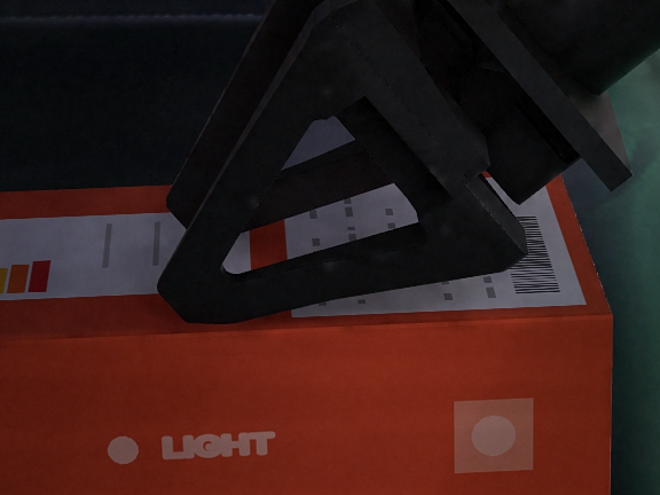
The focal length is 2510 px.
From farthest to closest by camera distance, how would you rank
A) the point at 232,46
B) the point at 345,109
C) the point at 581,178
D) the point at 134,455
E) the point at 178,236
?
1. the point at 232,46
2. the point at 581,178
3. the point at 178,236
4. the point at 134,455
5. the point at 345,109

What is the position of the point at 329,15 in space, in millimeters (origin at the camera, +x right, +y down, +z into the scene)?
(0, -48, 519)

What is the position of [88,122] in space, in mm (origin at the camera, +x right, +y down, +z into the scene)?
(-82, -43, 859)

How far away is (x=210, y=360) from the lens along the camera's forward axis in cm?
55.9

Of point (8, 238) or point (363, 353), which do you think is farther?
point (8, 238)

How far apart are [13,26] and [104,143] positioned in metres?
0.141

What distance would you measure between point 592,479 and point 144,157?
11.40 inches

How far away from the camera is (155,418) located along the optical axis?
56.4 cm

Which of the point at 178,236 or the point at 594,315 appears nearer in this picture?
the point at 594,315

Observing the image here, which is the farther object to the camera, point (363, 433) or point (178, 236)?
point (178, 236)

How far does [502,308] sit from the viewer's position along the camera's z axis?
1.850ft

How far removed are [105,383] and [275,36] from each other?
9.4cm

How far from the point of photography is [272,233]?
609mm

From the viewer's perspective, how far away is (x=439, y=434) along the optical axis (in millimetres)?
569

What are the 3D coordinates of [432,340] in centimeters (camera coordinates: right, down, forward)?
(2.3, 2.1, 56.0)

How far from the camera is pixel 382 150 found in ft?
1.757

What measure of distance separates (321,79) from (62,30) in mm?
448

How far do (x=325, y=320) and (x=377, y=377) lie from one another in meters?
0.017

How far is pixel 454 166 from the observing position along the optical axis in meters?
0.526

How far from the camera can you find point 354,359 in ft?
1.840

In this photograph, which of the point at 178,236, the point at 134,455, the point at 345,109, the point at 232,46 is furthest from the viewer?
the point at 232,46

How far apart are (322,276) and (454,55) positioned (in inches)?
2.93

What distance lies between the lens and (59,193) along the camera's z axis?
0.638m
